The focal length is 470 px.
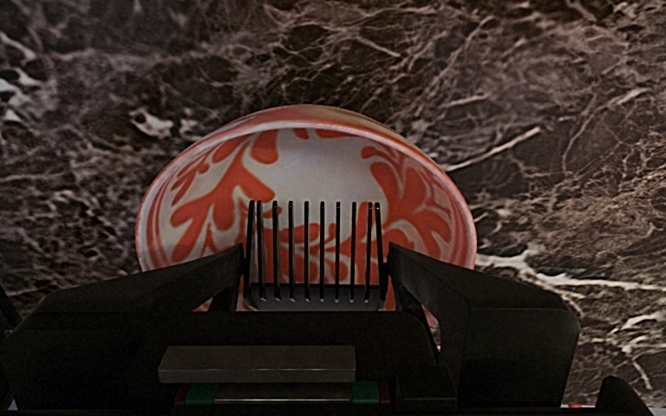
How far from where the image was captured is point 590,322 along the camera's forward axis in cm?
28.1

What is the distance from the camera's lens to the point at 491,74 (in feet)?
0.590

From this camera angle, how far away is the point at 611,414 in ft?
0.206

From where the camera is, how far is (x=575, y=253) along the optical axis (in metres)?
0.243

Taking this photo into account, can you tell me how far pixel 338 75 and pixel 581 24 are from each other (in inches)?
3.46

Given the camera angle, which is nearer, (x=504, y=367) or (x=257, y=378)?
(x=257, y=378)

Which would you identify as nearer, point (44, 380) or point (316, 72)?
point (44, 380)

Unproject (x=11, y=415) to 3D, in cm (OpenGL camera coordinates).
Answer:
(-4.8, -3.1, -7.1)

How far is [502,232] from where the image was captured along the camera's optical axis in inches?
9.19

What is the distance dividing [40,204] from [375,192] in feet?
0.518

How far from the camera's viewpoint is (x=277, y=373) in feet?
0.211

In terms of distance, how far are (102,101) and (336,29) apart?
3.83 inches

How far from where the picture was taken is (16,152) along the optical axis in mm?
204

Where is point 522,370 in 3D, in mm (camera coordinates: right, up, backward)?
(35, -30, -87)

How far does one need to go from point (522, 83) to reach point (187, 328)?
6.22 inches

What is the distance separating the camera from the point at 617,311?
0.274 m

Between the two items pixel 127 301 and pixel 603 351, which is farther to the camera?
pixel 603 351
